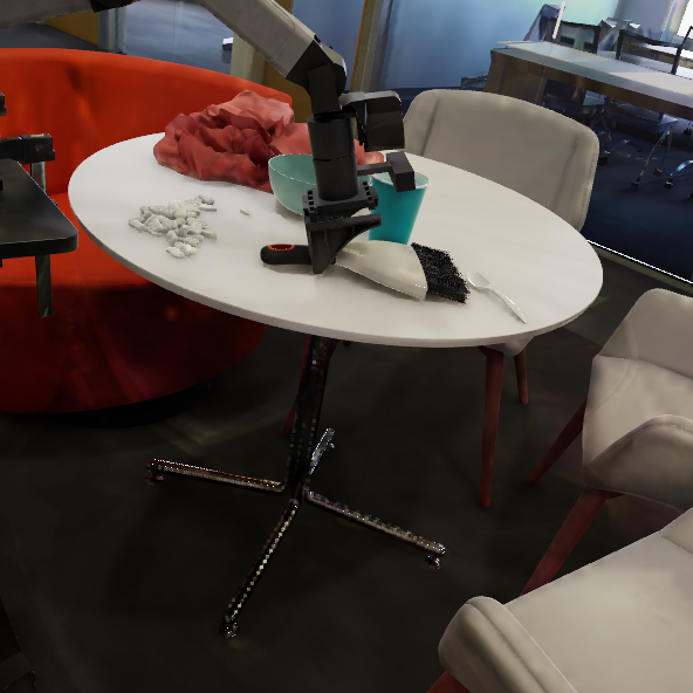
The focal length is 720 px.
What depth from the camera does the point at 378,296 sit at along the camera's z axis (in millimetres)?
972

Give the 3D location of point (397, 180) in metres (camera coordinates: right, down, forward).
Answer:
(0.065, -0.212, 0.912)

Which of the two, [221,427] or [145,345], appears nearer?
[145,345]

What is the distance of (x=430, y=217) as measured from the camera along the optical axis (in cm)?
129.1

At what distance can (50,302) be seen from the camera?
3.358 feet

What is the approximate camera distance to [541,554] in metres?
1.661

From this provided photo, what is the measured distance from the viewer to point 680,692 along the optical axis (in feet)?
2.756

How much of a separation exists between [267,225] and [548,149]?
1077mm

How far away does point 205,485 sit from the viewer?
168.4 centimetres

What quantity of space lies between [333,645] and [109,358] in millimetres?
809

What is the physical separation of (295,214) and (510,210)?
0.472 m

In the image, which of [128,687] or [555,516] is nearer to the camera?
[128,687]

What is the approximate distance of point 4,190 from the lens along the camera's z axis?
0.865m

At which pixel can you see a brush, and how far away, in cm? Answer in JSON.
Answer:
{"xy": [393, 265], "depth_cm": 98.9}

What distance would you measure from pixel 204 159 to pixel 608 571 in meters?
0.907

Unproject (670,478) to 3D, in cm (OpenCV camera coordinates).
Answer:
(52.2, 21.2, 114.3)

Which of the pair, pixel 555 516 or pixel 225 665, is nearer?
pixel 225 665

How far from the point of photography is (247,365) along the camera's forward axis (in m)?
2.142
